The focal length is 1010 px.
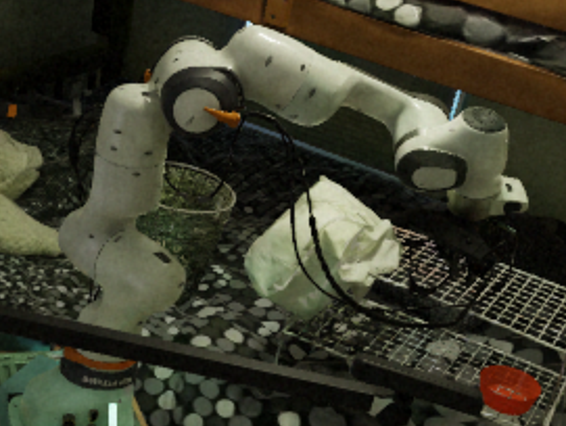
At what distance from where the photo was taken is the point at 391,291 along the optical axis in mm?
2565

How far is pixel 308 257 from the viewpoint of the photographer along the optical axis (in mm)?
1945

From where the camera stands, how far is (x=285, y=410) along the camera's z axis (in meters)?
2.089

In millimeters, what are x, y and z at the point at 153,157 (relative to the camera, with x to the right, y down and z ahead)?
(-198, -84, 1554)

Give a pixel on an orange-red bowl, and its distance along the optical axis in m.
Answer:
(498, 372), 1.998 m

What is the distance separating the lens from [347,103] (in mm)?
1661

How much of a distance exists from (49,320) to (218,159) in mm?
2080

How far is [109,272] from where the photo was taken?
5.311 feet

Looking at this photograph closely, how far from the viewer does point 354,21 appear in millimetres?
2226

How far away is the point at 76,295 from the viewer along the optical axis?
2328mm

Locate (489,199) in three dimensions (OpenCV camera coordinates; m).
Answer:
(0.335, -0.021, 1.661)

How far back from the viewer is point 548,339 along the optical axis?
99.27 inches
